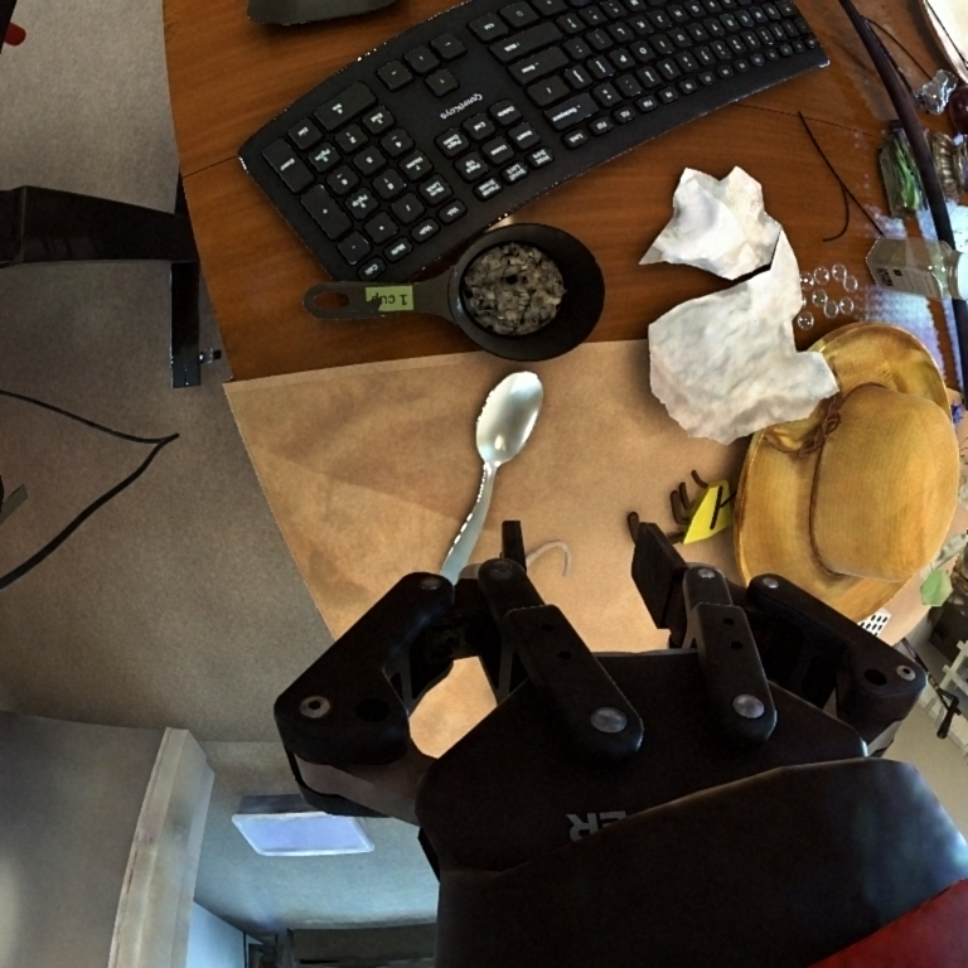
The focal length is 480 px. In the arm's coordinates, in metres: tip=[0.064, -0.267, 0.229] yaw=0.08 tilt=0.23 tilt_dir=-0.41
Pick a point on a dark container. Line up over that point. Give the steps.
Dark container: pixel (508, 293)
Where the gripper would land: (489, 412)
Gap right in the image ≈ 0.007 m
Gap up in the image ≈ 0.079 m
Image right, in the arm's axes = (cos(yaw), sin(yaw)) = (cos(0.08), sin(0.08)) = (0.997, 0.080)
Image up, in the arm's axes = (-sin(yaw), cos(yaw)) = (-0.080, 0.997)
Move = gap right × image right + gap up × image up = 0.007 × (0.997, 0.080) + 0.079 × (-0.080, 0.997) = (0.001, 0.079) m
Target = tip + move = (0.064, -0.267) + (0.001, 0.079) = (0.065, -0.188) m
Distance to move = √(0.001² + 0.079²) = 0.079 m
Lined up before moving (within 0.02 m)? 0.079 ≥ 0.02, so no
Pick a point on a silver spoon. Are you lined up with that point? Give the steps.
Silver spoon: pixel (512, 420)
Where the gripper would land: (489, 412)
Gap right in the image ≈ 0.016 m
Gap up in the image ≈ -0.007 m
Image right, in the arm's axes = (cos(yaw), sin(yaw)) = (cos(0.08), sin(0.08)) = (0.997, 0.080)
Image up, in the arm's axes = (-sin(yaw), cos(yaw)) = (-0.080, 0.997)
Move = gap right × image right + gap up × image up = 0.016 × (0.997, 0.080) + (-0.007) × (-0.080, 0.997) = (0.017, -0.006) m
Target = tip + move = (0.064, -0.267) + (0.017, -0.006) = (0.081, -0.273) m
Distance to move = √(0.017² + (-0.006)²) = 0.018 m
Lined up (within 0.02 m)? 0.018 < 0.02, so yes
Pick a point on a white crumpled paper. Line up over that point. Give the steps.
White crumpled paper: pixel (725, 386)
Where the gripper would land: (489, 412)
Gap right in the image ≈ 0.161 m
Gap up in the image ≈ 0.029 m
Image right, in the arm's axes = (cos(yaw), sin(yaw)) = (cos(0.08), sin(0.08)) = (0.997, 0.080)
Image up, in the arm's axes = (-sin(yaw), cos(yaw)) = (-0.080, 0.997)
Move = gap right × image right + gap up × image up = 0.161 × (0.997, 0.080) + 0.029 × (-0.080, 0.997) = (0.158, 0.042) m
Target = tip + move = (0.064, -0.267) + (0.158, 0.042) = (0.222, -0.225) m
Distance to move = √(0.158² + 0.042²) = 0.163 m
Lined up before moving (within 0.02 m)? 0.163 ≥ 0.02, so no
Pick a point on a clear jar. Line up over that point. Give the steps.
Clear jar: pixel (898, 265)
Where the gripper would land: (489, 412)
Gap right in the image ≈ 0.362 m
Gap up in the image ≈ 0.159 m
Image right, in the arm's axes = (cos(yaw), sin(yaw)) = (cos(0.08), sin(0.08)) = (0.997, 0.080)
Image up, in the arm's axes = (-sin(yaw), cos(yaw)) = (-0.080, 0.997)
Move = gap right × image right + gap up × image up = 0.362 × (0.997, 0.080) + 0.159 × (-0.080, 0.997) = (0.348, 0.187) m
Target = tip + move = (0.064, -0.267) + (0.348, 0.187) = (0.412, -0.080) m
Distance to move = √(0.348² + 0.187²) = 0.395 m
Lined up before moving (within 0.02 m)? 0.395 ≥ 0.02, so no
